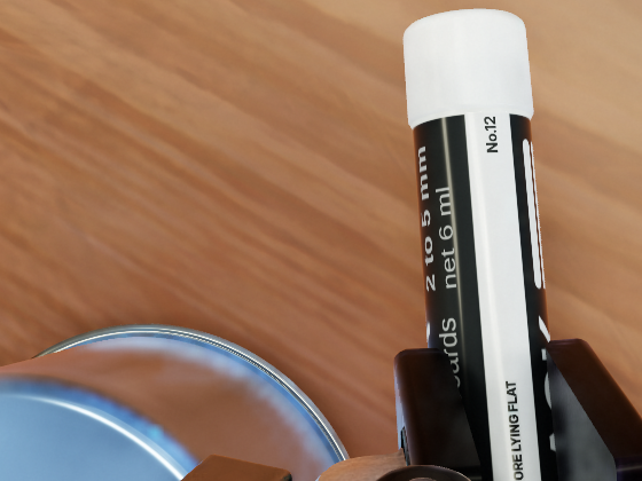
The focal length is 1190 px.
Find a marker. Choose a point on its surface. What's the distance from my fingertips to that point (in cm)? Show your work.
Where the fingertips would meet: pixel (491, 405), depth ≈ 16.9 cm
Marker: pixel (487, 301), depth ≈ 16.1 cm
Forward = object depth − fingertip depth = 16.1 − 16.9 = -0.8 cm
Right of the fingertips ≈ -0.2 cm
Down from the fingertips ≈ -1.6 cm
Distance = √(forward² + right² + down²) = √((-0.8)² + (-0.2)² + (-1.6)²) = 1.8 cm
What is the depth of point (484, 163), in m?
0.165
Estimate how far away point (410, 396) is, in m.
0.151
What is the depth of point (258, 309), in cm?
25.3
